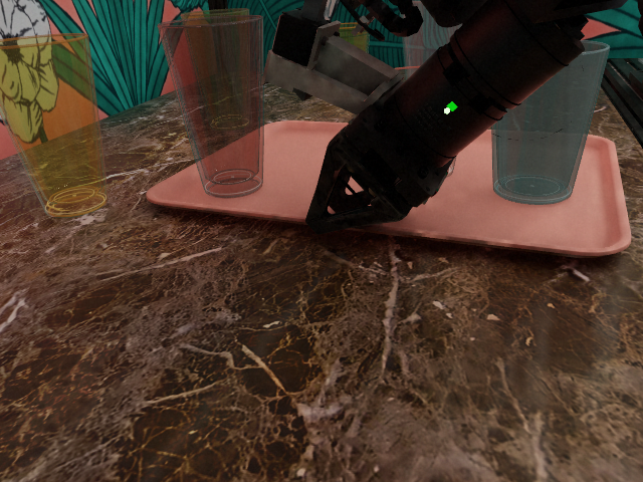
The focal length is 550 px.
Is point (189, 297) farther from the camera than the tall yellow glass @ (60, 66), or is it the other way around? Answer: tall yellow glass @ (60, 66)
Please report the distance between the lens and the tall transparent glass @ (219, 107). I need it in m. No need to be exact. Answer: 0.43
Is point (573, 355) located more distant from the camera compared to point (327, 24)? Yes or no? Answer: no
